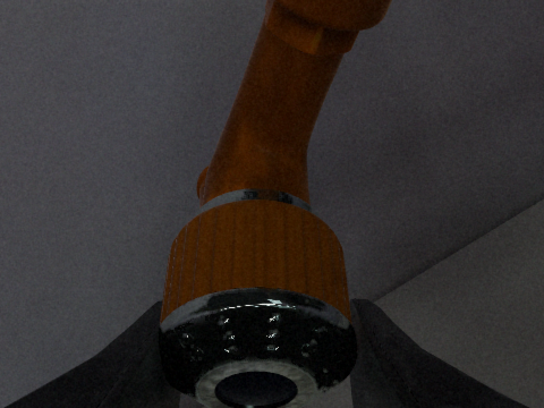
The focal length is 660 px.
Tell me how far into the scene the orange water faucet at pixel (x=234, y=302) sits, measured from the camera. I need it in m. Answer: Roughly 0.11 m.
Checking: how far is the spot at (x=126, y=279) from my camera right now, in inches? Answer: Roughly 20 in.
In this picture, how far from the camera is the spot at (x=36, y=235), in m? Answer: Roughly 0.48 m.
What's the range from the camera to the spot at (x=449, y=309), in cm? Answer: Roughly 51 cm.
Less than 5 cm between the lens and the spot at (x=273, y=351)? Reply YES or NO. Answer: NO.
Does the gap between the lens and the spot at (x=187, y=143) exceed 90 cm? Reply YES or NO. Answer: NO.
